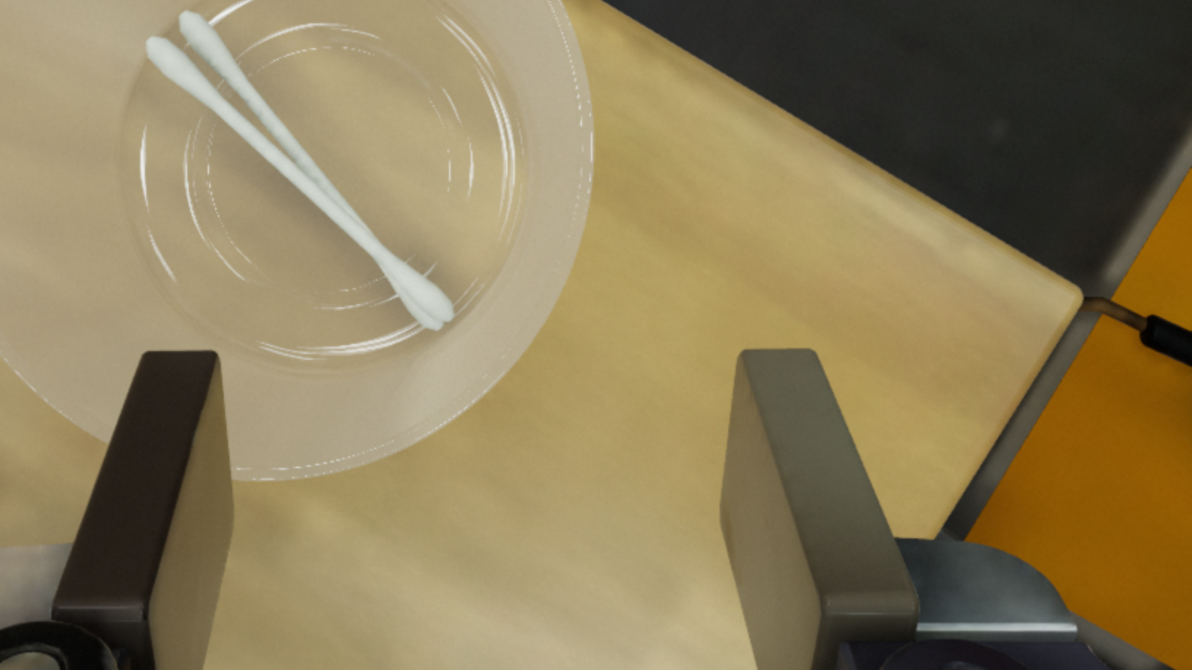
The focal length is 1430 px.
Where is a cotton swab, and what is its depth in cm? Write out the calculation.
Pixel: (193, 81)
Opposite edges: (148, 39), (451, 319)
Span in pixels = √((451 − 148)² + (319 − 39)²) = 413 px
Actual span ≈ 7.6 cm
Distance from the camera = focal length × actual span / span in pixels = 1430 × 7.6 / 413 = 26.3 cm
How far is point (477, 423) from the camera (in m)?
0.286
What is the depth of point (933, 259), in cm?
28.3
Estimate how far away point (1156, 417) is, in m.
1.020
